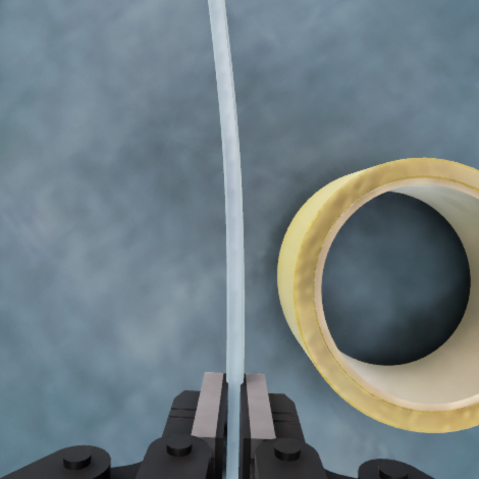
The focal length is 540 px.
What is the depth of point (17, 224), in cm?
25.8
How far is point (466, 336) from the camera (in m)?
0.242
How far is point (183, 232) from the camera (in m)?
0.258
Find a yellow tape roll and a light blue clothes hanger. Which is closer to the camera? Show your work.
Yellow tape roll: at (422, 388), depth ≈ 21.7 cm
Light blue clothes hanger: at (229, 183), depth ≈ 13.9 cm
Compare the depths: 13.9 < 21.7
Closer: light blue clothes hanger
